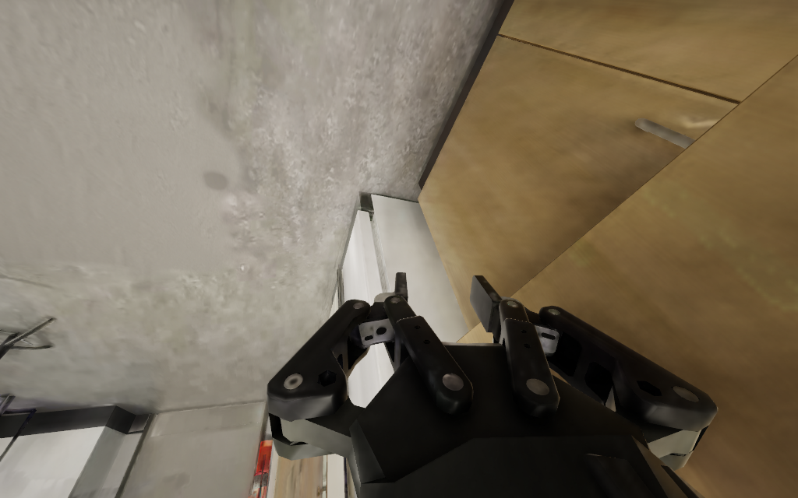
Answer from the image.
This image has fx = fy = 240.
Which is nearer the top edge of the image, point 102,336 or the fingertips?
the fingertips
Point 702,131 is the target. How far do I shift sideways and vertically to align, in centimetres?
right: 27, up: 11
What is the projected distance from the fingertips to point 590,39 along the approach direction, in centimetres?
26
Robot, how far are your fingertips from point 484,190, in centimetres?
41
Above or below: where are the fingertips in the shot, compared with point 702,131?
below
